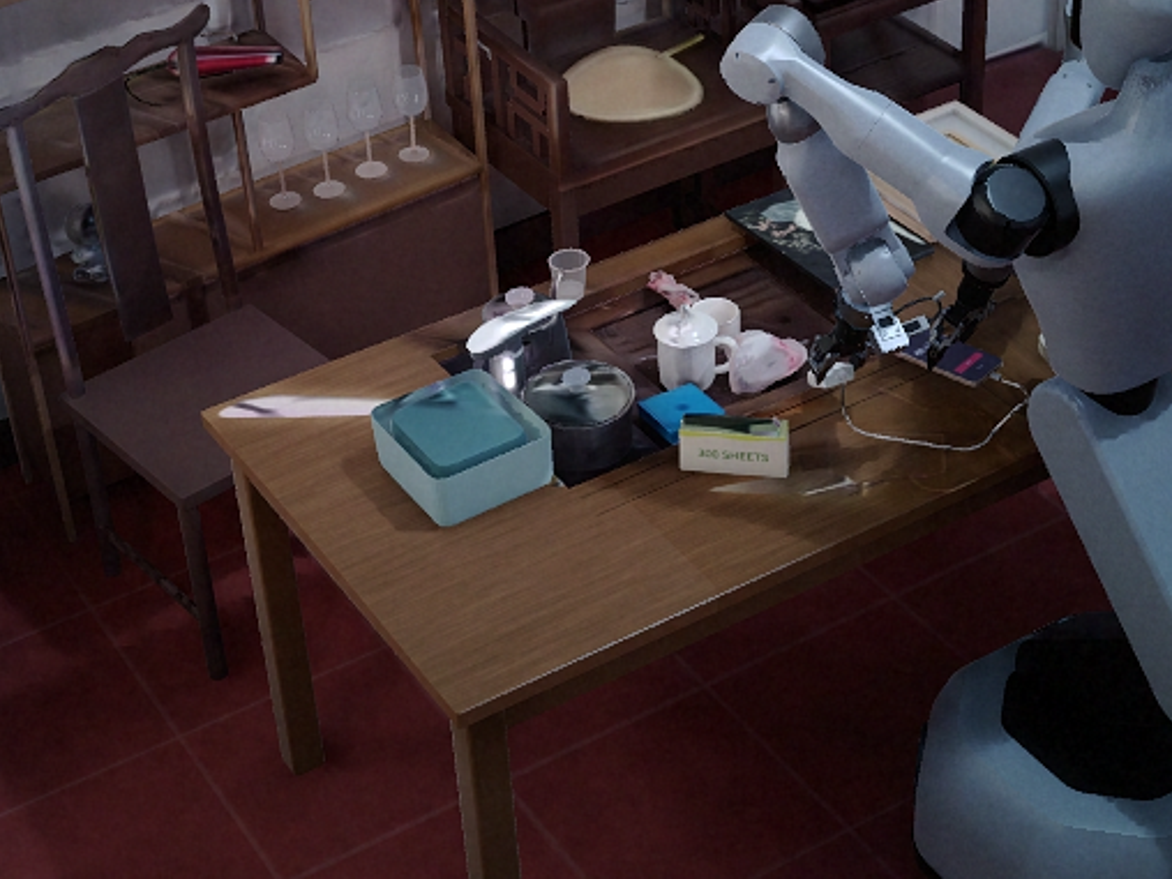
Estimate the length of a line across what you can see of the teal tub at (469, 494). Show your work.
Real size ≈ 22.5 cm
Opposite edges: (390, 475), (537, 416)
Size in pixels = √((537 − 390)² + (475 − 416)²) = 158 px
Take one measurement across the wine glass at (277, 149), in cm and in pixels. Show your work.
Real size ≈ 19.2 cm
Opposite edges: (273, 111), (284, 209)
Size in pixels = √((284 − 273)² + (209 − 111)²) = 99 px
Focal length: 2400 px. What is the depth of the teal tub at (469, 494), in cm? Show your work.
Depth = focal length × real size ÷ size in pixels = 2400 × 22.5 ÷ 158 = 341.8 cm
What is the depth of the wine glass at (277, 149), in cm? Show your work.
Depth = focal length × real size ÷ size in pixels = 2400 × 19.2 ÷ 99 = 465.5 cm
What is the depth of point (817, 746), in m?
3.917
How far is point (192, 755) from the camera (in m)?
4.007
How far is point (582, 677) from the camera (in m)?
3.154
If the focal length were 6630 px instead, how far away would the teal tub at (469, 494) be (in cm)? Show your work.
Depth = focal length × real size ÷ size in pixels = 6630 × 22.5 ÷ 158 = 944.1 cm
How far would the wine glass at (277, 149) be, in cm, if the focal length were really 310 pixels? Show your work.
Depth = focal length × real size ÷ size in pixels = 310 × 19.2 ÷ 99 = 60.1 cm
